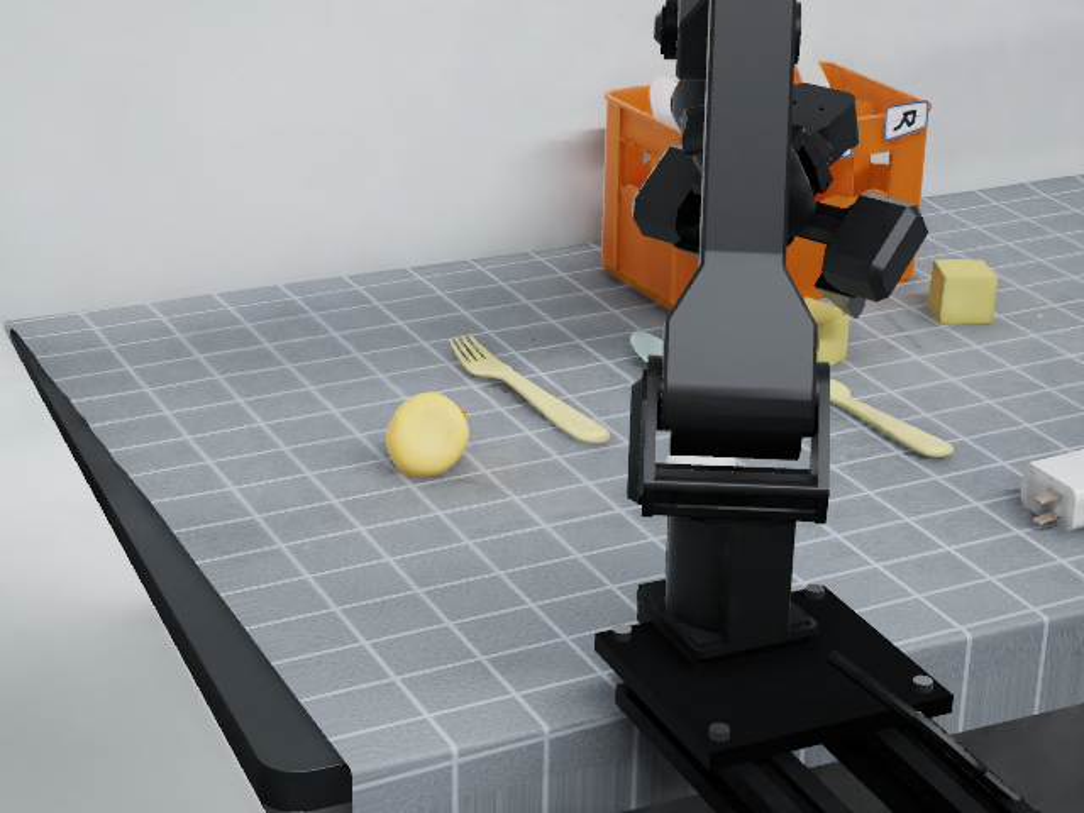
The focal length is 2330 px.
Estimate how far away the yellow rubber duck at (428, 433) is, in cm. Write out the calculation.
True span ≈ 5.0 cm
Endpoints: (396, 466), (457, 405)
Span in pixels = √((457 − 396)² + (466 − 405)²) = 86 px
Depth = focal length × true span ÷ span in pixels = 2330 × 5.0 ÷ 86 = 135.5 cm
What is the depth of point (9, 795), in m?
0.986
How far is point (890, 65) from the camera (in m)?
1.764
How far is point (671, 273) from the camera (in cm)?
157.9
